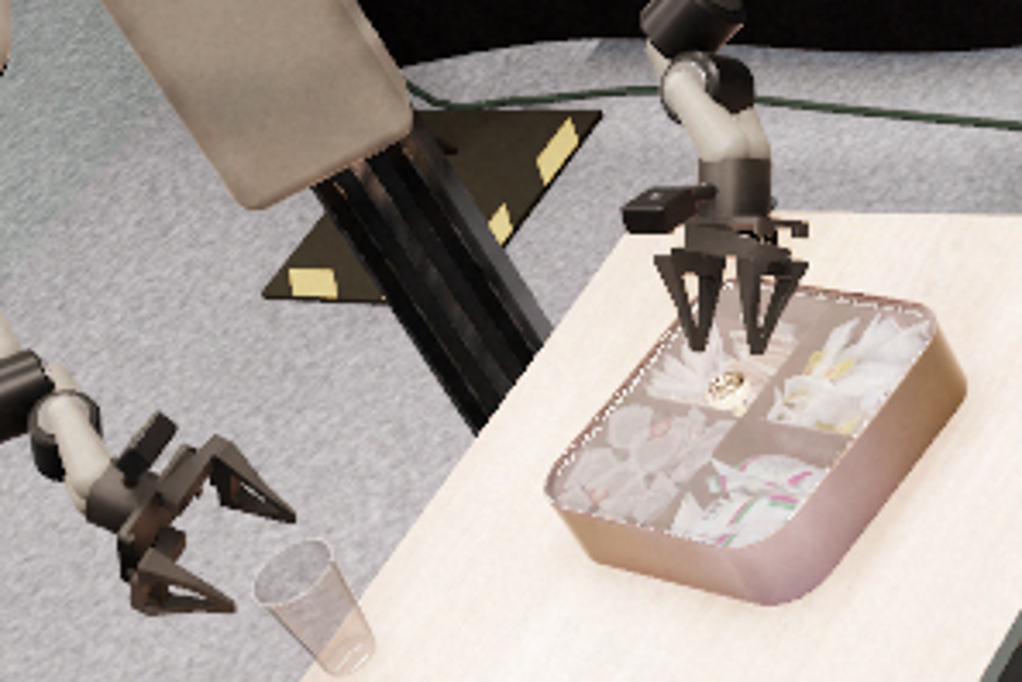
What's the actual width across the clear cup @ column 328, row 607? -> roughly 6 cm
What's the biggest dimension of the clear cup @ column 328, row 607? -> Best guess, 11 cm.
Please report the distance between the lens and the brown tea box @ column 875, row 473. -> Maybe 259 cm.
